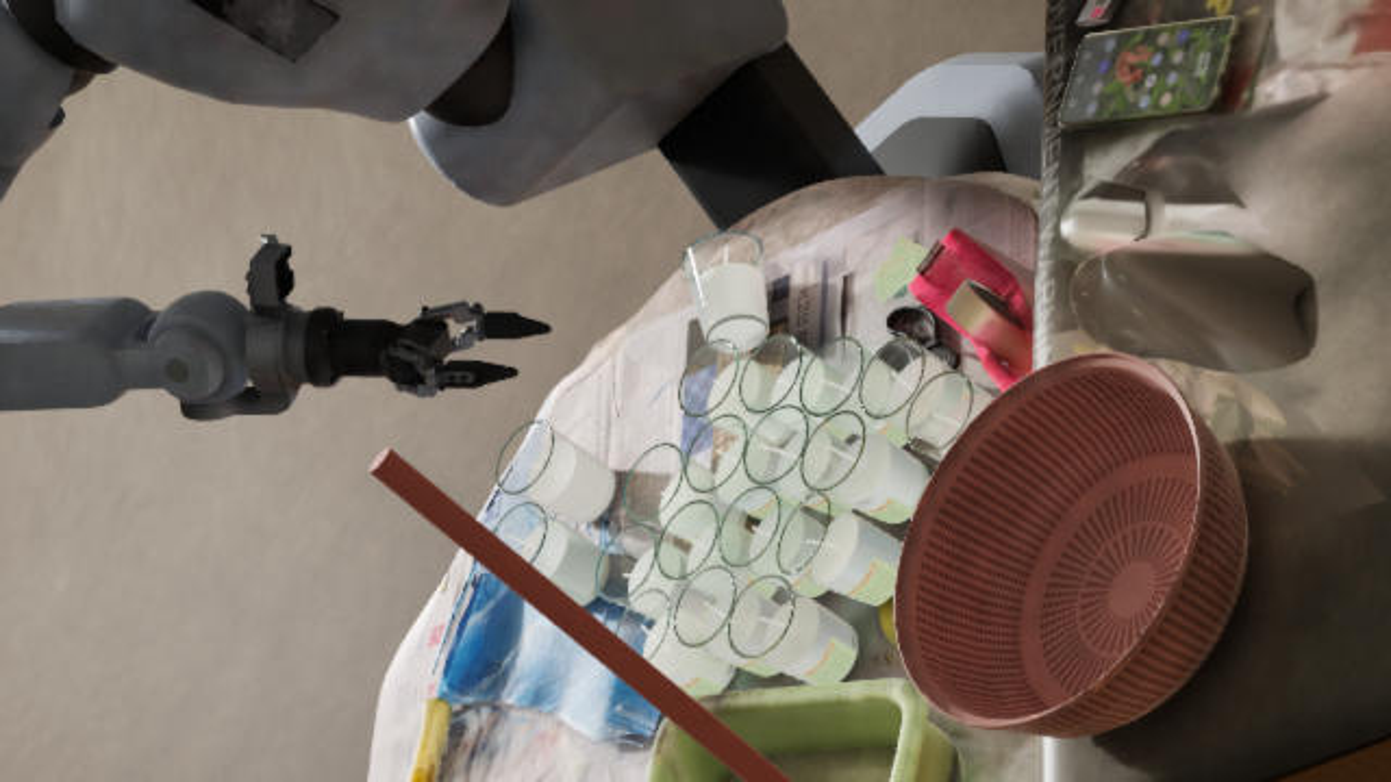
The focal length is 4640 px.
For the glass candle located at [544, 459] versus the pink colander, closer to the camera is the pink colander.
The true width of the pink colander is 0.27 m.
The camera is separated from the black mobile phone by 3.32 m.
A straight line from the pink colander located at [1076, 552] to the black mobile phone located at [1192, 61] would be 0.38 m long.
